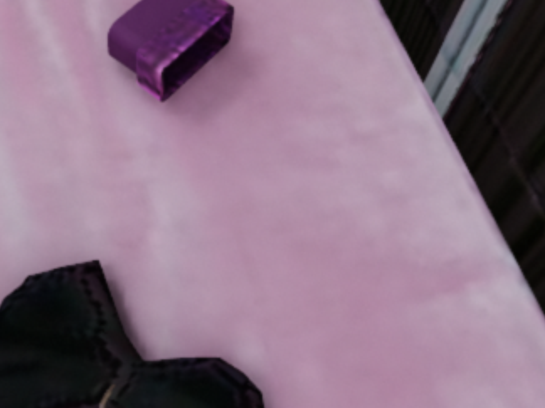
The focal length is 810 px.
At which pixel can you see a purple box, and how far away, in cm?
(160, 22), 47.8 cm

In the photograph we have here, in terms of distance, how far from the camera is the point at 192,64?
503 mm

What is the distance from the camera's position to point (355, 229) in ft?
1.518

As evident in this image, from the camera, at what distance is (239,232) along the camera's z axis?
1.481ft

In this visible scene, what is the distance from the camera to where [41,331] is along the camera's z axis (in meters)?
0.379

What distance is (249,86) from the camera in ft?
1.653

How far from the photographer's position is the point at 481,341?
1.434 feet

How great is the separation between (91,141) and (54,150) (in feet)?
0.066

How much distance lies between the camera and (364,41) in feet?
1.758

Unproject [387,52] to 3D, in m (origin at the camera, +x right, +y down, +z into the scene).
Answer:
(0.076, -0.098, 0.534)

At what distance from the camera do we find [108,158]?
0.464m

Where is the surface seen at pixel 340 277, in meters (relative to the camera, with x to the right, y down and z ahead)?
(0.038, 0.041, 0.446)
